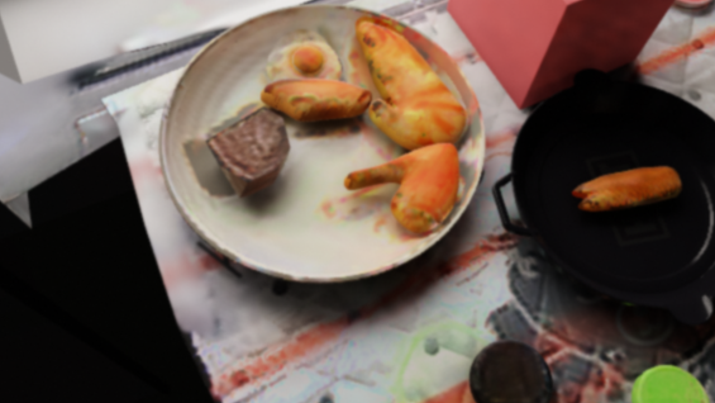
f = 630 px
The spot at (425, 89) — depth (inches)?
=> About 15.4 inches.
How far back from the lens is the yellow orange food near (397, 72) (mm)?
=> About 398 millimeters.
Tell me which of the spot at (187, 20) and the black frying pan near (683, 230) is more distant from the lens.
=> The spot at (187, 20).
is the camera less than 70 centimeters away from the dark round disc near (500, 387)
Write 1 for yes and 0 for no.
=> 1
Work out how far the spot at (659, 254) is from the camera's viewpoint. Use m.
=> About 0.371 meters.
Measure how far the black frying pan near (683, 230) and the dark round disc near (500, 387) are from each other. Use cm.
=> About 15.4 centimeters.
